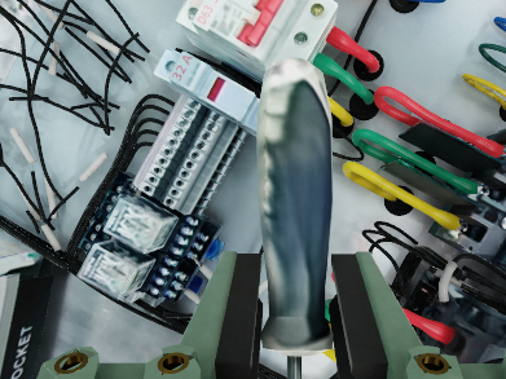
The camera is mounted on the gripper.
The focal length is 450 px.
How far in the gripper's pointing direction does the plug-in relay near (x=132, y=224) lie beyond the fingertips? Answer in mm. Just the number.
101
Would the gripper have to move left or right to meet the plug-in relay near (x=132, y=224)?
left
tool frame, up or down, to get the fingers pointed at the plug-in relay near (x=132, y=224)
down
